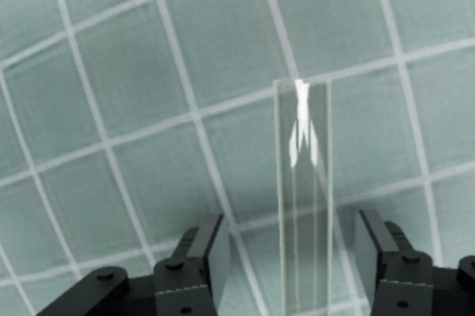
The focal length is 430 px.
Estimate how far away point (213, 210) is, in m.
0.167
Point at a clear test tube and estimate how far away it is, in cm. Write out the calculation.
Pixel: (312, 182)
Edges: (278, 206), (332, 204)
Span in the image = √((332 − 278)² + (206 − 204)²) = 54 px
Real span ≈ 1.8 cm
Distance from the camera = focal length × real span / span in the image = 430 × 1.8 / 54 = 14.3 cm
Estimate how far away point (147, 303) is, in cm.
10.8
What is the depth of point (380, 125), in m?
0.154
